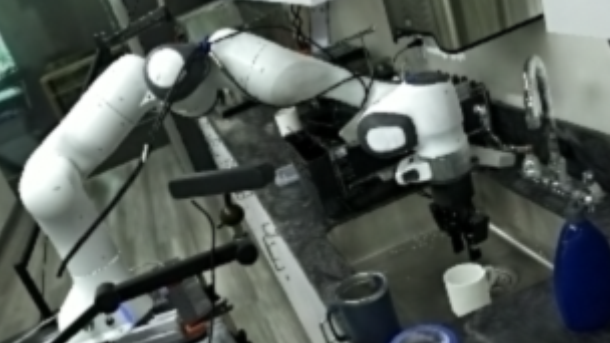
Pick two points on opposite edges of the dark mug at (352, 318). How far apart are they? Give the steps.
Real size: about 11.5 cm
Edge pixels: (329, 326), (395, 304)
Size in the image = sqrt((395 - 329)^2 + (326 - 304)^2) = 70 px
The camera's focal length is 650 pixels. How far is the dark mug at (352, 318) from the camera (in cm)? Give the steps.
Distance = focal length * real size / size in the image = 650 * 11.5 / 70 = 106.8 cm
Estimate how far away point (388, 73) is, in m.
2.05
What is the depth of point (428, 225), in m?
1.62
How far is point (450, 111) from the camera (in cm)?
107.0
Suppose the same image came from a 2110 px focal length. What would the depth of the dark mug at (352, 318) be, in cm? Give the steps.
Distance = focal length * real size / size in the image = 2110 * 11.5 / 70 = 346.6 cm
